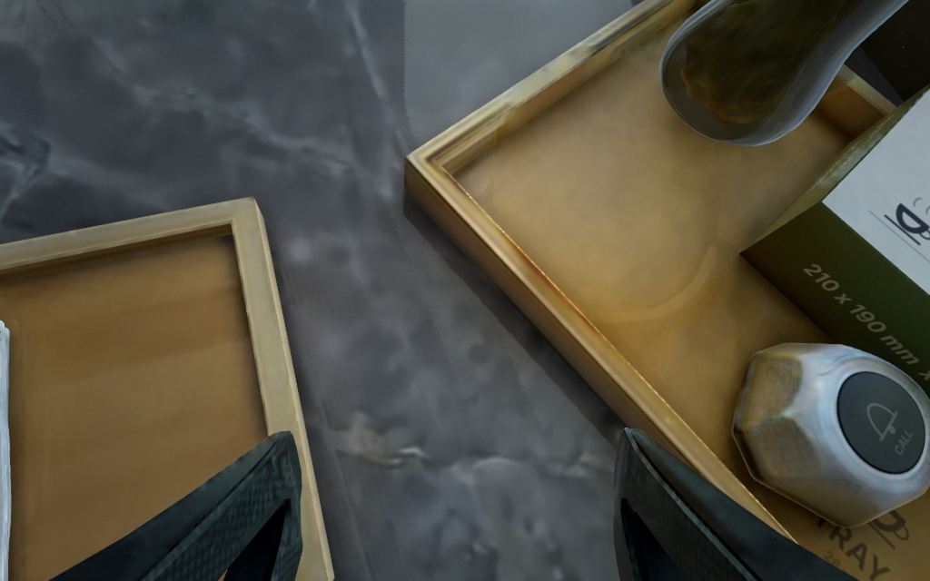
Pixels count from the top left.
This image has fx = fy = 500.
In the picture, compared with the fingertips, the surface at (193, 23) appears higher.
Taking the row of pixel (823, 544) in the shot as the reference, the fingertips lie above it.
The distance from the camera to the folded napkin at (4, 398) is 16.1 centimetres.
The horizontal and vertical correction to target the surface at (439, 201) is 0.7 centimetres to the left and 1.3 centimetres up.
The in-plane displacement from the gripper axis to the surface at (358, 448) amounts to 3.7 centimetres to the left and 6.3 centimetres down.
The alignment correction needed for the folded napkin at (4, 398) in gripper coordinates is 14.5 centimetres to the left and 3.1 centimetres down.
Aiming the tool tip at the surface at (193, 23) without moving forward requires 12.7 centimetres to the left and 7.8 centimetres up.
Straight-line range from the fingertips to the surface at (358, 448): 9.9 centimetres.
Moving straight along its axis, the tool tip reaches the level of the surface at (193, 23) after 20.4 centimetres.
